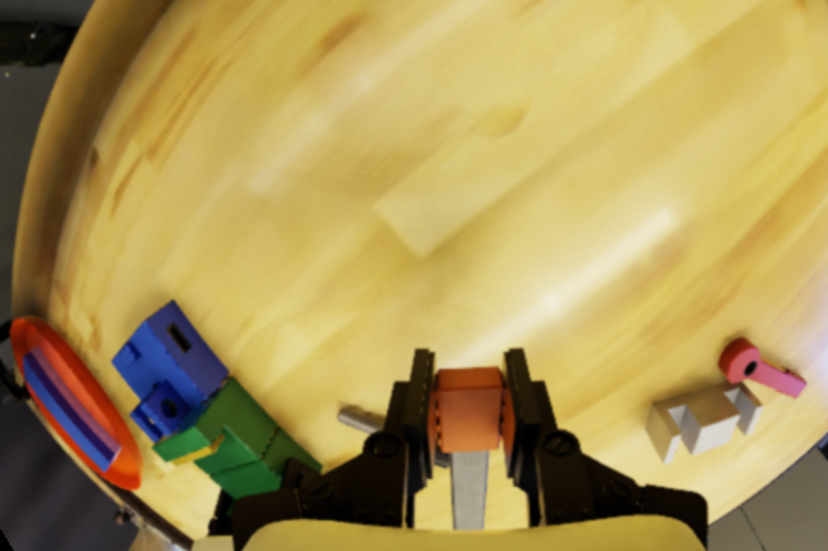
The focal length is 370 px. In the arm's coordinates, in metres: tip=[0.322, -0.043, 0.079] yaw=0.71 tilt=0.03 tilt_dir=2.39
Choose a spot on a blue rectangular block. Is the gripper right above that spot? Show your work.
Blue rectangular block: at (103, 443)
Where the gripper would land: (467, 310)
Gap right in the image ≈ -0.402 m
Gap up in the image ≈ -0.185 m
Image right, in the arm's axes = (cos(yaw), sin(yaw)) = (cos(0.71), sin(0.71)) = (0.758, 0.652)
Image up, in the arm's axes = (-sin(yaw), cos(yaw)) = (-0.652, 0.758)
Move = gap right × image right + gap up × image up = -0.402 × (0.758, 0.652) + (-0.185) × (-0.652, 0.758) = (-0.184, -0.402) m
Goal = tip + move = (0.322, -0.043) + (-0.184, -0.402) = (0.138, -0.445) m
Distance to move = √((-0.184)² + (-0.402)²) = 0.442 m
Lined up (within 0.02 m)? 0.442 ≥ 0.02, so no
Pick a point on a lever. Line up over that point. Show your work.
Lever: at (749, 366)
Where the gripper would land: (467, 310)
Gap right in the image ≈ 0.199 m
Gap up in the image ≈ -0.047 m
Image right, in the arm's axes = (cos(yaw), sin(yaw)) = (cos(0.71), sin(0.71)) = (0.758, 0.652)
Image up, in the arm's axes = (-sin(yaw), cos(yaw)) = (-0.652, 0.758)
Move = gap right × image right + gap up × image up = 0.199 × (0.758, 0.652) + (-0.047) × (-0.652, 0.758) = (0.181, 0.094) m
Goal = tip + move = (0.322, -0.043) + (0.181, 0.094) = (0.503, 0.051) m
Distance to move = √(0.181² + 0.094²) = 0.204 m
Lined up to begin with (within 0.02 m)? 0.204 ≥ 0.02, so no
